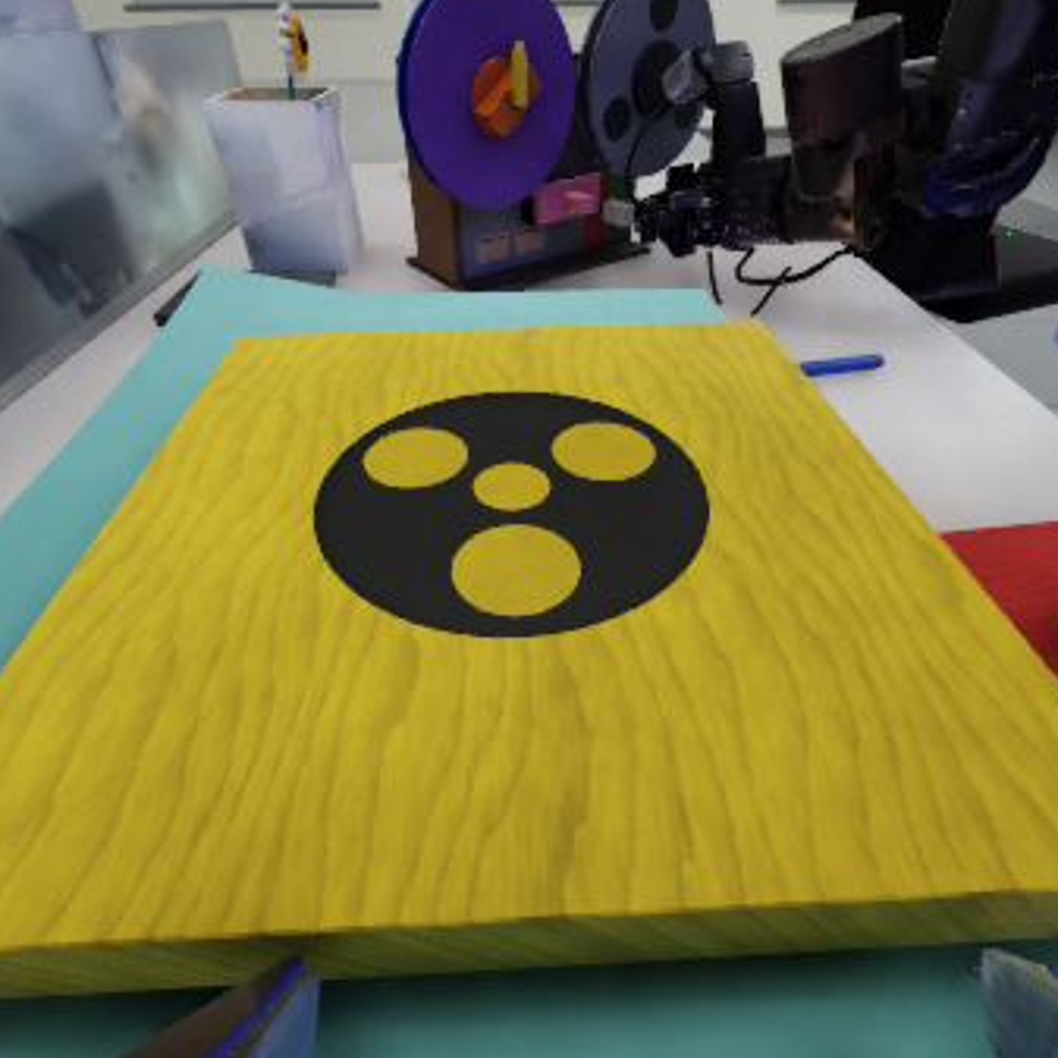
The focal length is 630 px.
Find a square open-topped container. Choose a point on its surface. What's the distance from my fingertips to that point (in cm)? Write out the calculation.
Where the fingertips would meet: at (621, 994), depth ≈ 6.0 cm
Square open-topped container: at (309, 196), depth ≈ 49.1 cm
Forward = object depth − fingertip depth = 49.1 − 6.0 = 43.1 cm
Right of the fingertips ≈ -17.7 cm
Down from the fingertips ≈ -29.5 cm
Distance = √(forward² + right² + down²) = √(43.1² + (-17.7)² + (-29.5)²) = 55.1 cm
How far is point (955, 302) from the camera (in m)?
1.24
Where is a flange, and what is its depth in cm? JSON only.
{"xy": [494, 171], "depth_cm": 43.1}
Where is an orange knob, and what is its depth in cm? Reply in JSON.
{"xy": [497, 76], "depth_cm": 39.6}
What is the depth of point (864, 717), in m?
0.08
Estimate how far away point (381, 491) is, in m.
0.11
